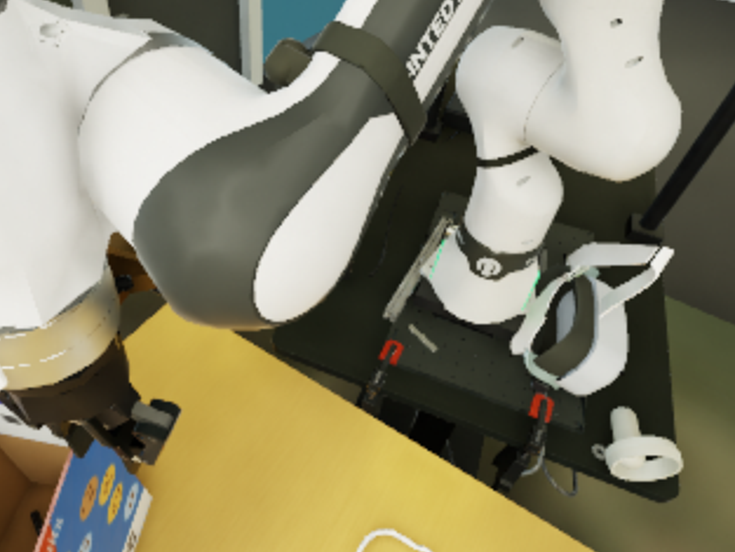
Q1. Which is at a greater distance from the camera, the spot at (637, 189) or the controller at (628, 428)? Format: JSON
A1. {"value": "spot at (637, 189)"}

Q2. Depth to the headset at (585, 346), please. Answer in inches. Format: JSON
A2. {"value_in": 28.2}

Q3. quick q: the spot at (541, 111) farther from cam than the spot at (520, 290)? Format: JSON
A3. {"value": false}

